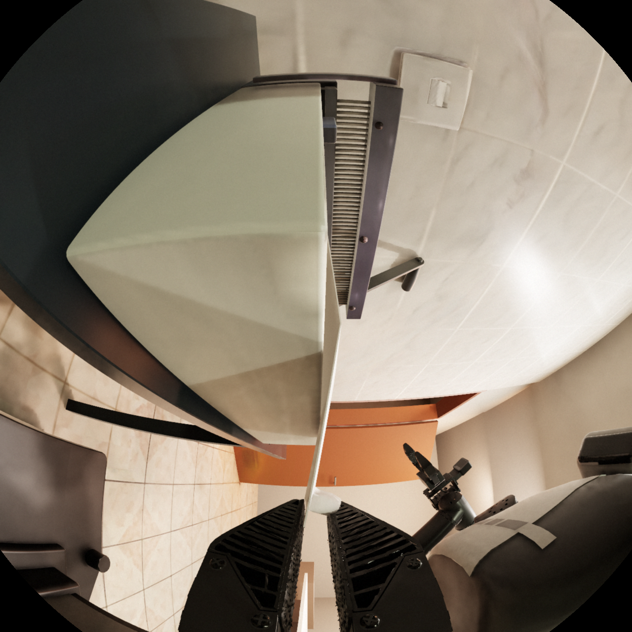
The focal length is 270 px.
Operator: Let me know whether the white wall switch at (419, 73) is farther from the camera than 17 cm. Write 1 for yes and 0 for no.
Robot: 1
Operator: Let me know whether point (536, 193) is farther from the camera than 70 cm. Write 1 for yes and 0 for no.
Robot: 0
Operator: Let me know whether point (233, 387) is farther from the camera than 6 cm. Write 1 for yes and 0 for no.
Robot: 1
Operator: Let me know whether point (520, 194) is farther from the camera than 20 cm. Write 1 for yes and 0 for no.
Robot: 1
